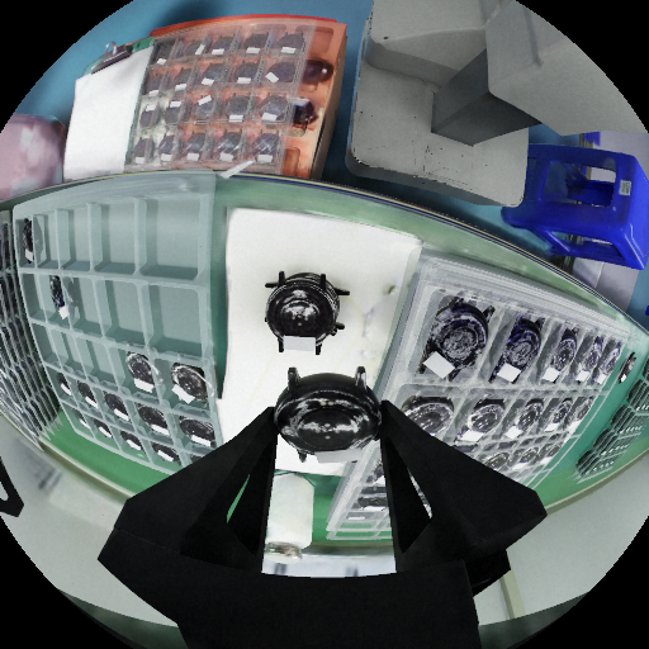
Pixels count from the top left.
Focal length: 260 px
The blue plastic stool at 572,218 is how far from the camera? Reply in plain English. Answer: The distance between the lens and the blue plastic stool at 572,218 is 0.452 m.
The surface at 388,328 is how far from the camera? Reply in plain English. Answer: The distance between the lens and the surface at 388,328 is 0.186 m.
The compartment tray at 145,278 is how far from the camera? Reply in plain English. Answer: The distance between the lens and the compartment tray at 145,278 is 0.151 m.
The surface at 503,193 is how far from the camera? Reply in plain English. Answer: The distance between the lens and the surface at 503,193 is 0.515 m.
